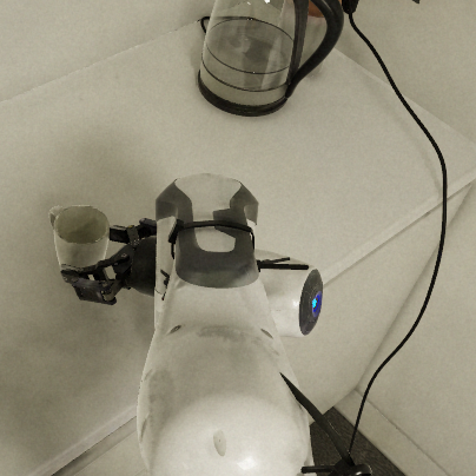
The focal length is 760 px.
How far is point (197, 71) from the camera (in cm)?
136.3
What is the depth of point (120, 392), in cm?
94.0
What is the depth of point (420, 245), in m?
1.38
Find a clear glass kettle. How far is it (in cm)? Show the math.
Pixel: (233, 60)
Edge pixels: (201, 53), (329, 53)
Apparent span = 329 − 201 = 128 px
Actual span ≈ 21.2 cm
Depth = focal length × actual span / apparent span = 760 × 21.2 / 128 = 125.9 cm
